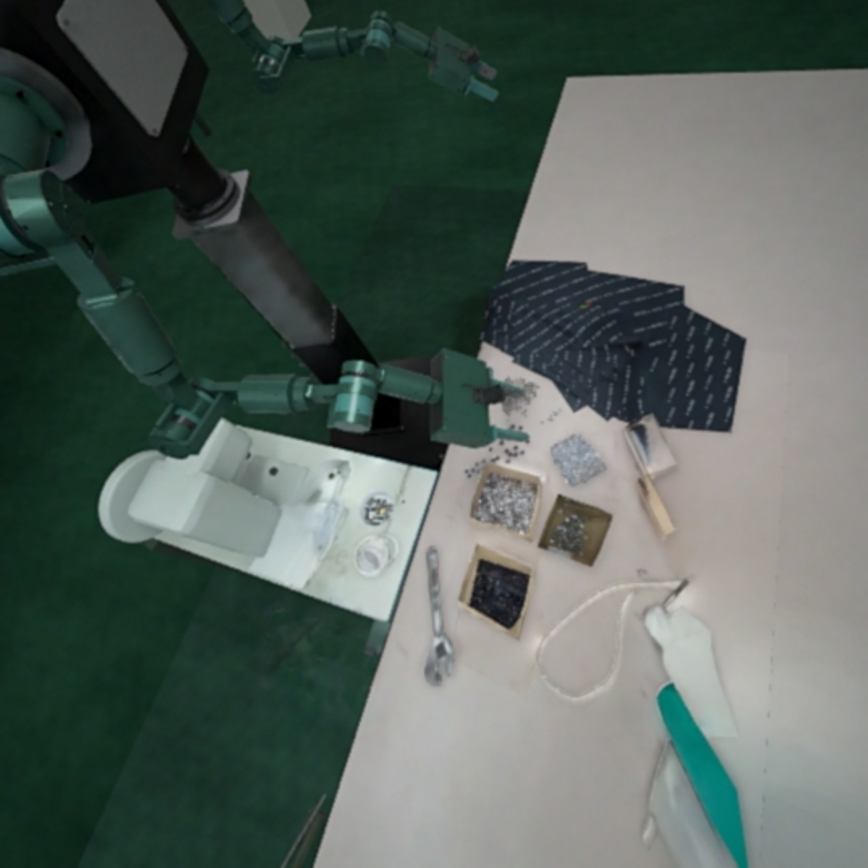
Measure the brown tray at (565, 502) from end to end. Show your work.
Real span ≈ 14.4 cm
Endpoints: (547, 519), (603, 540)
Span in the image = √((603 − 547)² + (540 − 519)²) = 60 px
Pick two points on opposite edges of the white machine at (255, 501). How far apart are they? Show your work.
Real span ≈ 53.6 cm
Endpoints: (120, 465), (338, 524)
Span in the image = √((338 − 120)² + (524 − 465)²) = 226 px
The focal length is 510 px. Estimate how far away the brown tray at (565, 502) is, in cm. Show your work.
Depth = focal length × real span / span in the image = 510 × 14.4 / 60 = 122.4 cm
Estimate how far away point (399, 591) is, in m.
1.322
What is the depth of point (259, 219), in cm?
112.4
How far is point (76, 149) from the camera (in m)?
0.688
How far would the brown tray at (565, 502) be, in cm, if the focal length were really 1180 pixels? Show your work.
Depth = focal length × real span / span in the image = 1180 × 14.4 / 60 = 283.2 cm
